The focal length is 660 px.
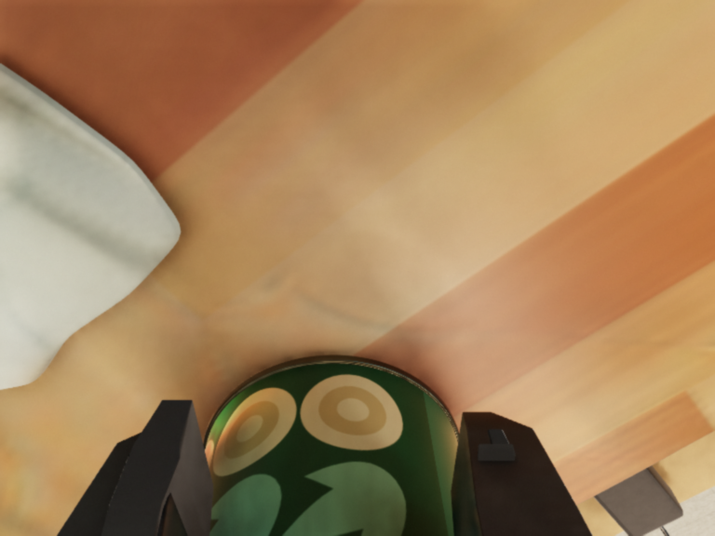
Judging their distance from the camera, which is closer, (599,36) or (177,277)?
(599,36)

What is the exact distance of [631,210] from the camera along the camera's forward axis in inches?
5.40

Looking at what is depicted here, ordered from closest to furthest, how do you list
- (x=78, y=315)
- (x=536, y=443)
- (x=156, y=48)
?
(x=536, y=443)
(x=156, y=48)
(x=78, y=315)

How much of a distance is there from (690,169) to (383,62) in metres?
0.07

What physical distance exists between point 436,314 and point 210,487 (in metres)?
0.06

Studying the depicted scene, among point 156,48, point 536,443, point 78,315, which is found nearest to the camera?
point 536,443

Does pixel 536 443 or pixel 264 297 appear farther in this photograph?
pixel 264 297

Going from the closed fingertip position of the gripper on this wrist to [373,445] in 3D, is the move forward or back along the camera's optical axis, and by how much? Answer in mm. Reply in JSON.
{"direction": "forward", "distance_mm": 23}

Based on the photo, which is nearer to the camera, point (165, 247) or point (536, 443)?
point (536, 443)

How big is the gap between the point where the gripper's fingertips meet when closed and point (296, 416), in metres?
0.03

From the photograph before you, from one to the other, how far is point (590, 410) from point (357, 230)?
0.08 metres

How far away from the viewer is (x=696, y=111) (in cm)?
12.7

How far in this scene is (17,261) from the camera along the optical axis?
13.3cm

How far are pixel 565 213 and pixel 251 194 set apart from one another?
65 mm

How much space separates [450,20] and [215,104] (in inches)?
1.81

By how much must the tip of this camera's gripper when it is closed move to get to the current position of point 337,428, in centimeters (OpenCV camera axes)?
(0.0, 0.3, 2.5)

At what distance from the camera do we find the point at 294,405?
0.14m

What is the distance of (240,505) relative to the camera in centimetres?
12.0

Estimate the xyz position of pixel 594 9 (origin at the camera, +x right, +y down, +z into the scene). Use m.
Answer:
(0.042, -0.046, 0.118)

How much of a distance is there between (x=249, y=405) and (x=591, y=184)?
87 mm

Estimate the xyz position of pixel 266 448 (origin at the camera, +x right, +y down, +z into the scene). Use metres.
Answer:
(-0.018, 0.036, 0.130)

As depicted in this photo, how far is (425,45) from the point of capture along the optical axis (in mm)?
120

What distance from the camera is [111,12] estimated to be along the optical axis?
4.57 inches

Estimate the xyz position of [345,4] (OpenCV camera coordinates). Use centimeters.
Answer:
(-0.2, -4.7, 11.6)

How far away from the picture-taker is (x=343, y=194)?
134mm

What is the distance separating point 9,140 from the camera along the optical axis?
118mm

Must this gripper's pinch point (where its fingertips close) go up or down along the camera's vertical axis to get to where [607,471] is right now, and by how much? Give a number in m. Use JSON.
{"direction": "down", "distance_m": 0.024}
